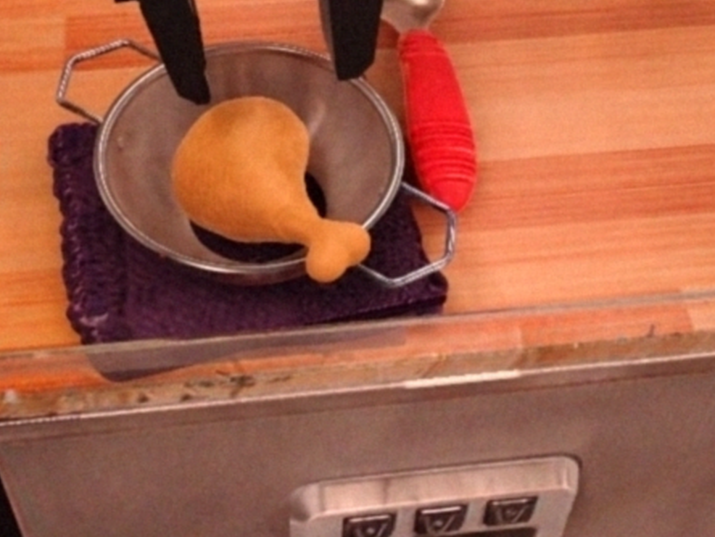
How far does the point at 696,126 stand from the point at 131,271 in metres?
0.208

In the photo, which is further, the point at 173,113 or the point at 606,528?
the point at 606,528

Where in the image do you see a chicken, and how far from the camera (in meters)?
(258, 152), 0.388 meters

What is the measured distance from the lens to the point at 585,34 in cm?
49.4

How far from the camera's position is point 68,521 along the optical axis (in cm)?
50.8

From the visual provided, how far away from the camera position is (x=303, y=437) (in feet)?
1.568

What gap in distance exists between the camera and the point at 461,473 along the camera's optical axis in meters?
0.510

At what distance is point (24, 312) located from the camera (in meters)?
0.413

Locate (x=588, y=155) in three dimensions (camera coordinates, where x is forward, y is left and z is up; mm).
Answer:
(457, -81, 40)

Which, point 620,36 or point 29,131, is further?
point 620,36

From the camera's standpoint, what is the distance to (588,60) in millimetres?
486

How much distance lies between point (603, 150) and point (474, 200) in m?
0.052

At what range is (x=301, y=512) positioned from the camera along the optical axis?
1.666ft

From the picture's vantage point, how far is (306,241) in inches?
14.58

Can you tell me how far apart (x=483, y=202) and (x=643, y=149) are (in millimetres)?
63

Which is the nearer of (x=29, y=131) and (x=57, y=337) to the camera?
(x=57, y=337)

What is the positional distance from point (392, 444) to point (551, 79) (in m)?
0.148

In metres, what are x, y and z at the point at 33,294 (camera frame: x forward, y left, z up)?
(0.417, 0.104, -0.008)
